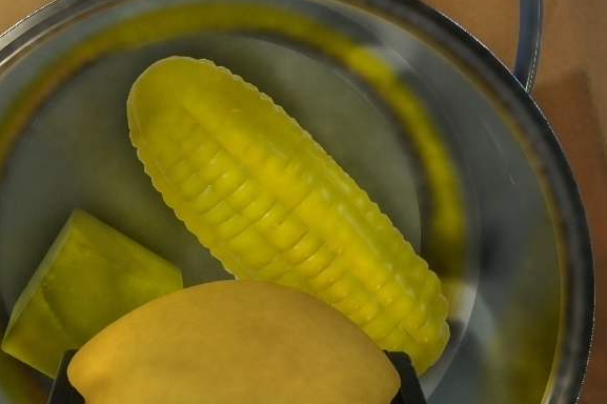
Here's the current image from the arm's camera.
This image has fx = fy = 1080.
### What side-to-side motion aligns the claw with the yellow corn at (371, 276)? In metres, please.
0.029 to the right

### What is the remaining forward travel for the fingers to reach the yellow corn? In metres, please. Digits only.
0.014

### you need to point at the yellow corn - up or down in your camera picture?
up

